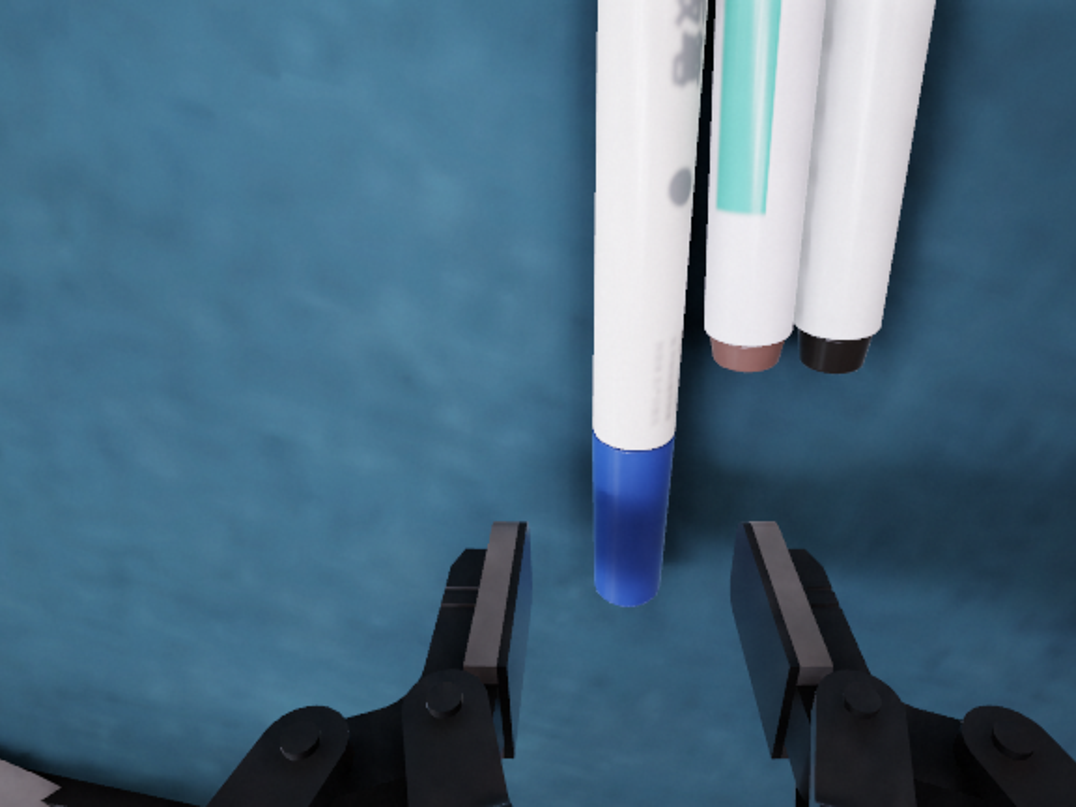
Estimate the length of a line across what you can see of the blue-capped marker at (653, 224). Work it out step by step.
Real span ≈ 1.6 cm
Opposite edges: (596, 223), (690, 225)
Span in the image = √((690 − 596)² + (225 − 223)²) = 94 px
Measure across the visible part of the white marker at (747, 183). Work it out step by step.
Real span ≈ 1.6 cm
Opposite edges: (710, 182), (806, 187)
Span in the image = √((806 − 710)² + (187 − 182)²) = 96 px
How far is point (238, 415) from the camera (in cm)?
15.6
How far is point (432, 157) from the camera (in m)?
0.130
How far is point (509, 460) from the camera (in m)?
0.162
